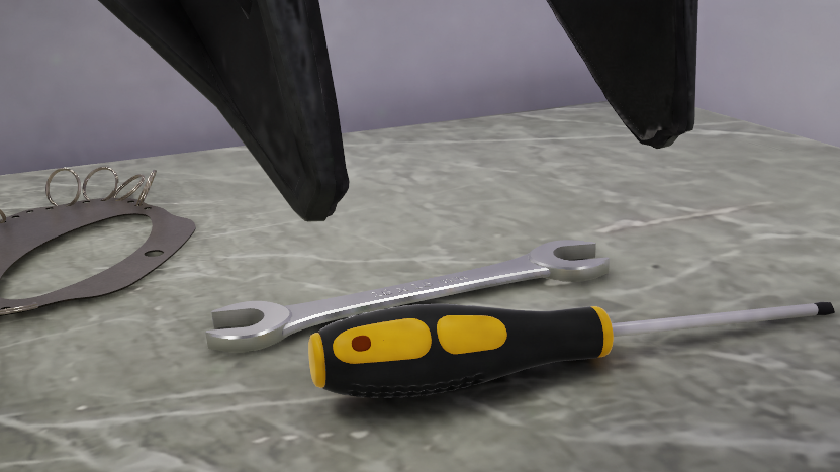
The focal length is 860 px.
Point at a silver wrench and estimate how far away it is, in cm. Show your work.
Position in the image: (533, 263)
Opposite edges: (206, 334), (599, 257)
Size in pixels = √((599 - 206)² + (334 - 257)²) = 400 px
True size ≈ 16.4 cm
Depth = focal length · true size / size in pixels = 860 · 16.4 / 400 = 35.3 cm
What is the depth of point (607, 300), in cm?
34.8
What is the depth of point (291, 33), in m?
0.127
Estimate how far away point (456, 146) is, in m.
0.594
